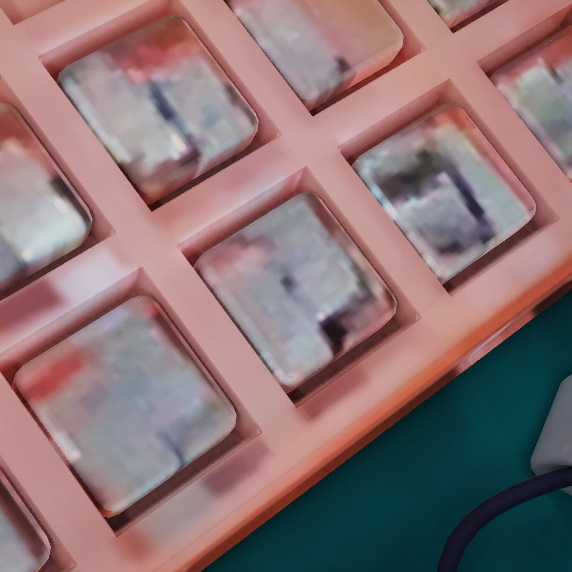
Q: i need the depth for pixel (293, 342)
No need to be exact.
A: Around 16 in.
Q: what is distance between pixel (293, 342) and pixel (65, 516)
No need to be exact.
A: Around 3 in.
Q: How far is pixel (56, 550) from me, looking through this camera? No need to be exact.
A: Around 14 in.
